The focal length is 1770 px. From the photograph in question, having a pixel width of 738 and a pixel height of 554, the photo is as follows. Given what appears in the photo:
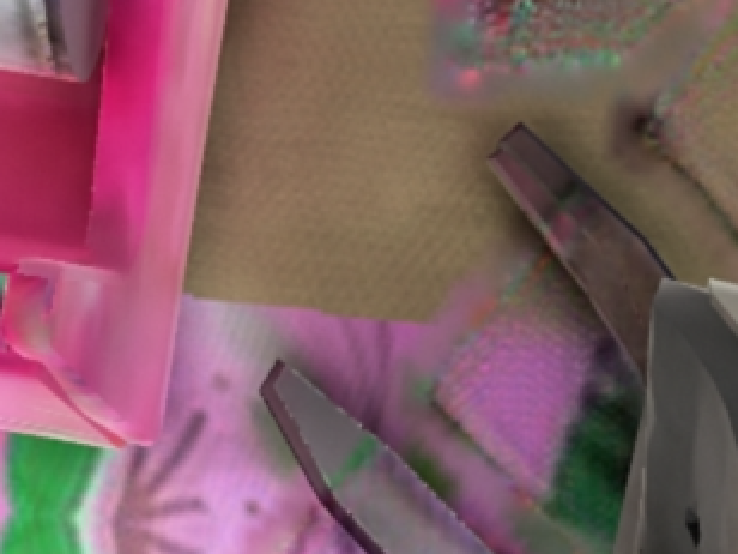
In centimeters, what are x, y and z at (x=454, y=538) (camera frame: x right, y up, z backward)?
(1.4, -4.3, -29.3)

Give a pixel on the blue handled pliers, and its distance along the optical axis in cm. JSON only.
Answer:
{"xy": [607, 269], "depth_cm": 29.7}

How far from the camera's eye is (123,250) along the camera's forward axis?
256mm

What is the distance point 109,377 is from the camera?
25.0cm

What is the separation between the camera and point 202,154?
0.998 ft

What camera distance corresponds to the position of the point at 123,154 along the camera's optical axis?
25.6 cm

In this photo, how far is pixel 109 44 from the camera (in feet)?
0.832

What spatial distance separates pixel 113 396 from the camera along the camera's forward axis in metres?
0.254

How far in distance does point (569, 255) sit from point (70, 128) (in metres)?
0.085

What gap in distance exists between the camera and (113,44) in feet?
0.831

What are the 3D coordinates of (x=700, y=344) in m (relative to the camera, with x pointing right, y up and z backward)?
(0.017, -0.004, -0.093)

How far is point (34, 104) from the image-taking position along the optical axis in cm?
28.0
